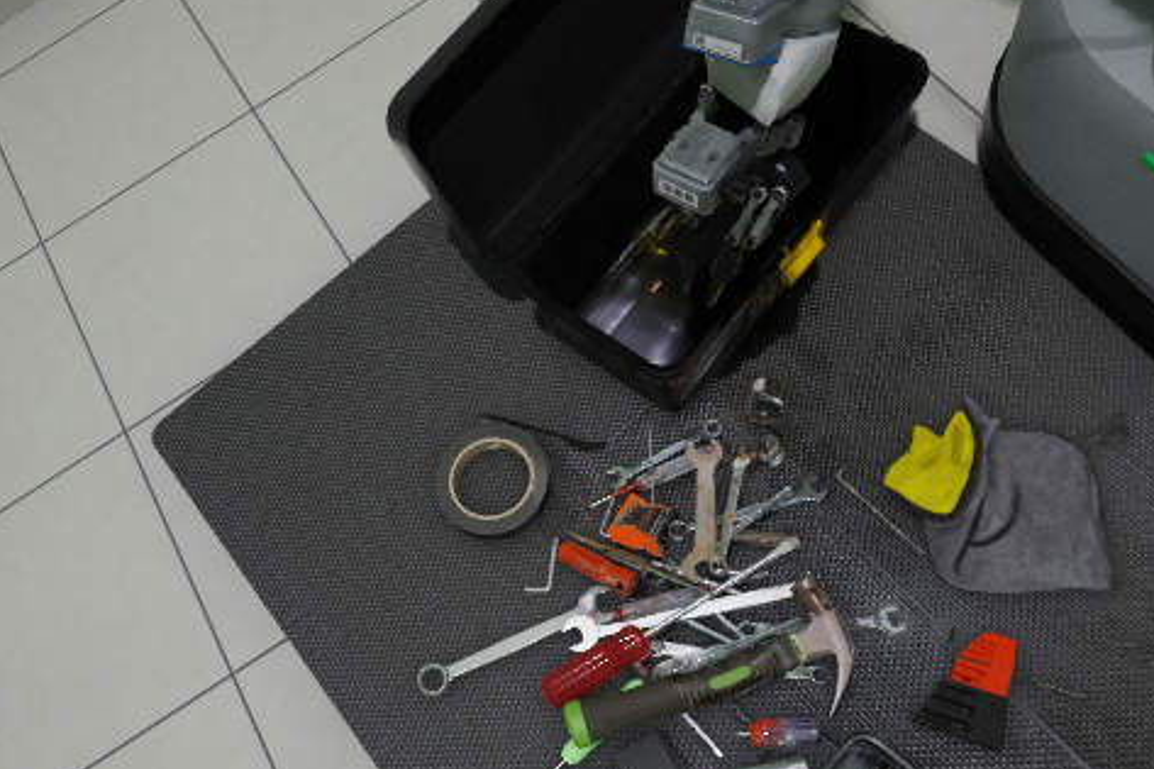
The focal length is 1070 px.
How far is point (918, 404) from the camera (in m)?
0.949
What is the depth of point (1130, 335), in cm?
92.9
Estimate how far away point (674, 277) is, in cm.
105.6
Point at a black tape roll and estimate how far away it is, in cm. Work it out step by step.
Location: (501, 433)
Opposite edges: (434, 482), (550, 482)
Span in the image = 550 - 434 = 116 px
Real span ≈ 11.0 cm
Distance = focal length · real span / span in the image = 1070 · 11.0 / 116 = 101.5 cm
